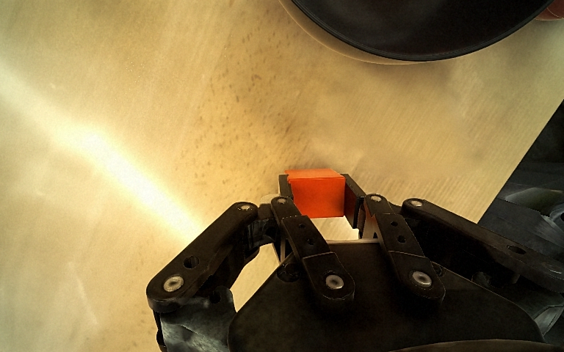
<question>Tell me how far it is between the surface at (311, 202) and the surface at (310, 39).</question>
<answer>Approximately 115 mm</answer>
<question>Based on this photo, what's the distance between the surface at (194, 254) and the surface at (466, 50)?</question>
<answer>Approximately 146 mm</answer>
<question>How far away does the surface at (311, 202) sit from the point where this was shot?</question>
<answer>Approximately 145 mm</answer>
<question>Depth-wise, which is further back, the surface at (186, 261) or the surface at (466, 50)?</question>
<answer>The surface at (466, 50)</answer>
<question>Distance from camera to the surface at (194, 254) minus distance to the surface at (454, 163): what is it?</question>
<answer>Approximately -105 mm</answer>
